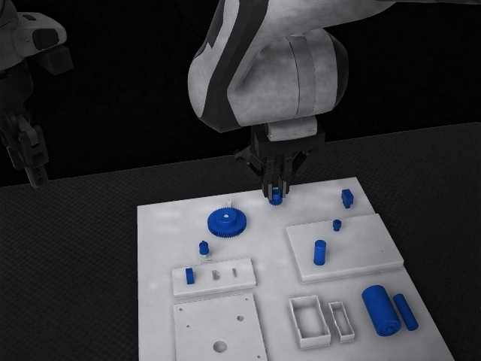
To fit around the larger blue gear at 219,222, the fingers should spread 6.2 cm.
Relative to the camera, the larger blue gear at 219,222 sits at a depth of 83.4 cm.
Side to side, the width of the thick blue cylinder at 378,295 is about 3.2 cm.
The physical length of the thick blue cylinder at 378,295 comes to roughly 6.6 cm.
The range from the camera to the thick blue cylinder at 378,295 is 69.1 cm.
